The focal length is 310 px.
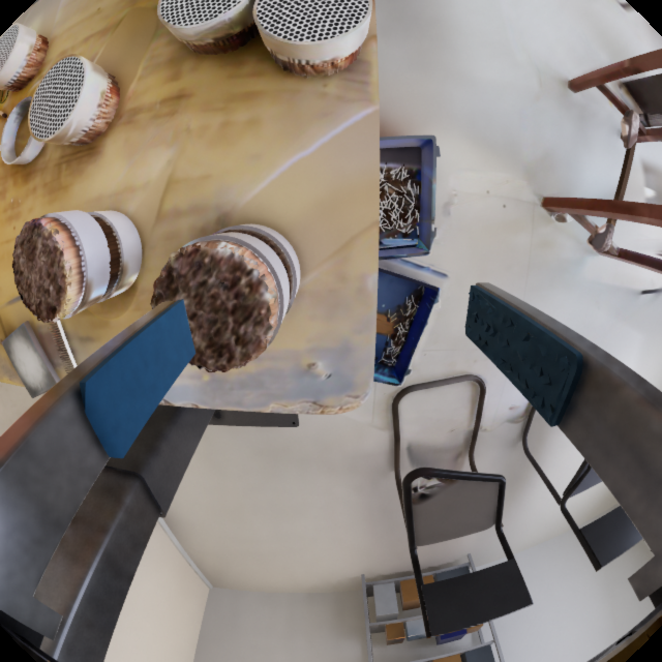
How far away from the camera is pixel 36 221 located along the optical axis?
15.5 centimetres

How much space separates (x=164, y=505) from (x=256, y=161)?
0.608 m

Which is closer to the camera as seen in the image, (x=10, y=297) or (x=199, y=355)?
(x=199, y=355)

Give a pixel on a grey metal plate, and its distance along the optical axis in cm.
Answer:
(36, 363), 31.0 cm

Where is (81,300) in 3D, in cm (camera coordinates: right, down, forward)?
(-21.8, -2.7, 20.3)

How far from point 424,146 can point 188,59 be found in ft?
3.158

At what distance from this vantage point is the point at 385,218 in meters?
1.067

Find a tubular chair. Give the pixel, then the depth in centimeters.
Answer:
(597, 534), 81.1 centimeters

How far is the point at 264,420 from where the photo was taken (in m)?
1.082

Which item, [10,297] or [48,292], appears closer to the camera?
[48,292]

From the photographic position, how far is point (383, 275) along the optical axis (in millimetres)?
1168

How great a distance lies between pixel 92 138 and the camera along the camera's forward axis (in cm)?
21.6

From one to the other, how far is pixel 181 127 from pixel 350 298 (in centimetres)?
24.7

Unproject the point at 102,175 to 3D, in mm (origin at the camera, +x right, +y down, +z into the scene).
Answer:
(-251, -172, 239)

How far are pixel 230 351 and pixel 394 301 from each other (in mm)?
1064

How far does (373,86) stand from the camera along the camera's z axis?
0.220 m

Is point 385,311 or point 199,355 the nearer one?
point 199,355

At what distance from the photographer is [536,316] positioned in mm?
64

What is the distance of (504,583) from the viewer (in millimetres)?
806
